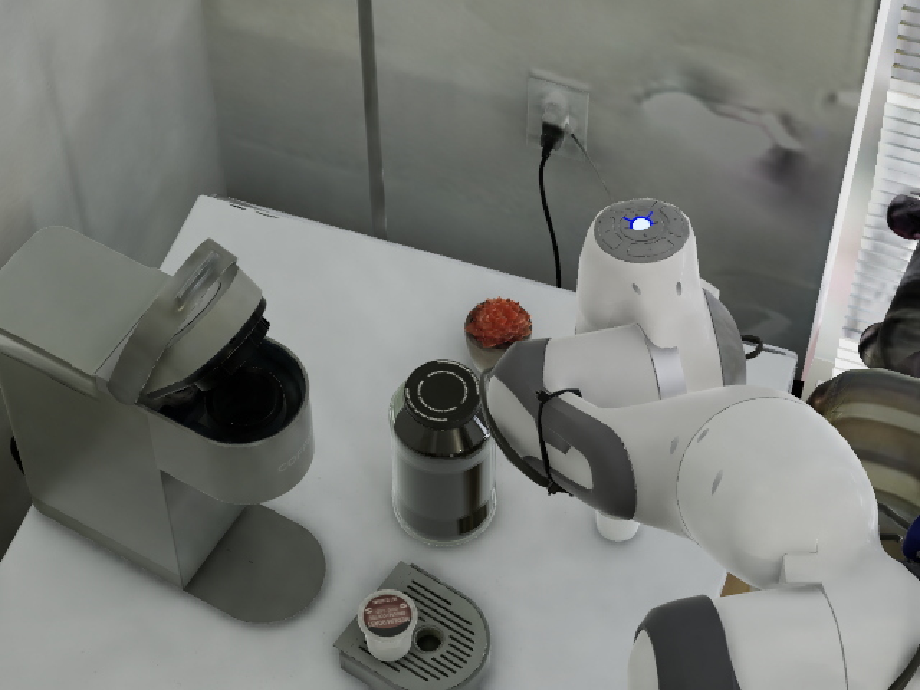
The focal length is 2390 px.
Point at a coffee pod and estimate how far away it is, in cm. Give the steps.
Location: (381, 631)
Edges: (387, 589), (387, 660)
Size in pixels = 660 - 589 = 71 px
Actual size ≈ 6.1 cm
Depth = focal length * actual size / size in pixels = 2390 * 6.1 / 71 = 205.3 cm
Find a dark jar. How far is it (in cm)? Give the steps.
Location: (446, 462)
Edges: (392, 463), (495, 460)
Size in pixels = sqrt((495 - 392)^2 + (463 - 460)^2) = 103 px
Actual size ≈ 8.7 cm
Depth = focal length * actual size / size in pixels = 2390 * 8.7 / 103 = 201.9 cm
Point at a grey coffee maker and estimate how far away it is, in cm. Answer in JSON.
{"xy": [137, 424], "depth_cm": 186.5}
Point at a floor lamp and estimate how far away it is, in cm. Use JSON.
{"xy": [373, 174], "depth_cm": 238.7}
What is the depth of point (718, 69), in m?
2.514
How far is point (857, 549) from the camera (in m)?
1.376
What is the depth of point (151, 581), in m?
2.071
